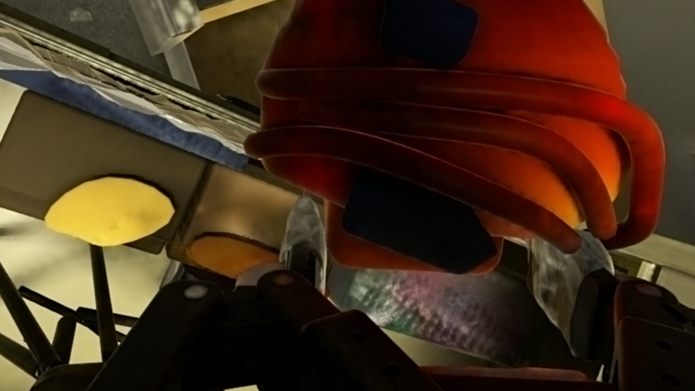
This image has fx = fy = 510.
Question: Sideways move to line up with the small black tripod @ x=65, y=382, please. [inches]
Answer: Left by 6.2 in

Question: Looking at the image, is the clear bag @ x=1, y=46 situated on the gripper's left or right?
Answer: Left

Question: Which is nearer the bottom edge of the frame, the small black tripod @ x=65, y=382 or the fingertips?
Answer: The small black tripod @ x=65, y=382

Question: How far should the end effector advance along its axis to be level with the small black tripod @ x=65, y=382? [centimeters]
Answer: 4.5 cm

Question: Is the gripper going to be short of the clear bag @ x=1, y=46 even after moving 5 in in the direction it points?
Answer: No

